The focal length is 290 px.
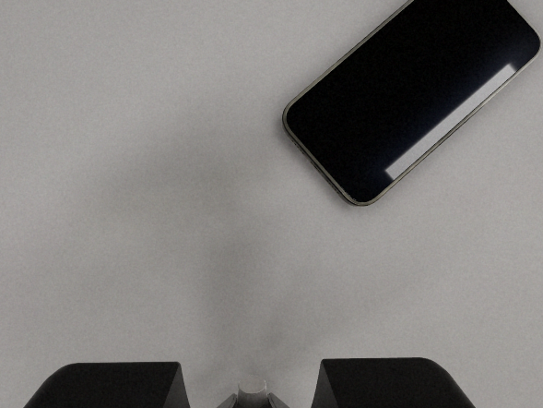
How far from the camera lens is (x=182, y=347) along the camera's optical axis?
0.524 feet

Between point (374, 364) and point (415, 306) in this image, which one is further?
point (415, 306)

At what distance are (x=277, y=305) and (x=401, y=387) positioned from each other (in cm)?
12.8

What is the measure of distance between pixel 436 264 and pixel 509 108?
105mm

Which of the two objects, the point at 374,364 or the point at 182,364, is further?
the point at 182,364

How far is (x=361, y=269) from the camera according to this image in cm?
16.8

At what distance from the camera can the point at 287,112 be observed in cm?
16.3

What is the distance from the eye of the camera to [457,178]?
17.5 centimetres

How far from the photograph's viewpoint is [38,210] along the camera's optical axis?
6.29 inches

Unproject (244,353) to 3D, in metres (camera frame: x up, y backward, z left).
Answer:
(-0.085, -0.161, 0.016)

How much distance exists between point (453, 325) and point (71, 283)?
0.22 meters

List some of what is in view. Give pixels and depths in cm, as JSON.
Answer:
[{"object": "black phone", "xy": [404, 106], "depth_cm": 16.6}]

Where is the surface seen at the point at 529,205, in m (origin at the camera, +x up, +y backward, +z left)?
(-0.001, -0.177, -0.153)

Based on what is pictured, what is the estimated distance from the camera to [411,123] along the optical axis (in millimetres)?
166

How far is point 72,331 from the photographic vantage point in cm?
15.7

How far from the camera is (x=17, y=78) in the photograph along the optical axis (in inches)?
6.45

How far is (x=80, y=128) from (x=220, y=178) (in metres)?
0.09

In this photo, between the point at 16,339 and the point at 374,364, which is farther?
the point at 16,339
